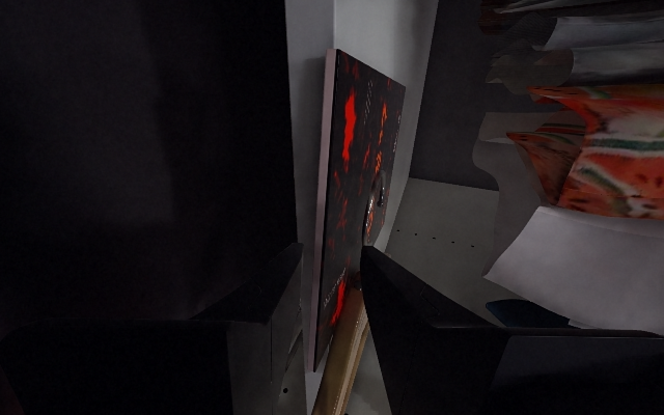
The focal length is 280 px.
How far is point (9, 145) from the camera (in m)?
0.107
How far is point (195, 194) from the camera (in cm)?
19.4
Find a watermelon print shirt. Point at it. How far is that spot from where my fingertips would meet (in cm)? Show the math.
Where the fingertips would meet: at (332, 256), depth: about 11.3 cm
Watermelon print shirt: at (601, 149), depth: about 17.2 cm
Forward = object depth - fingertip depth = 17.2 - 11.3 = 5.9 cm
Right of the fingertips: about 16.5 cm
Down from the fingertips: about -5.5 cm
Straight-line distance = sqrt(forward^2 + right^2 + down^2) = sqrt(5.9^2 + 16.5^2 + (-5.5)^2) = 18.4 cm
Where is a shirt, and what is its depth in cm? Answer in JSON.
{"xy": [617, 61], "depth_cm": 17.9}
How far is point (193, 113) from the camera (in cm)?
18.0
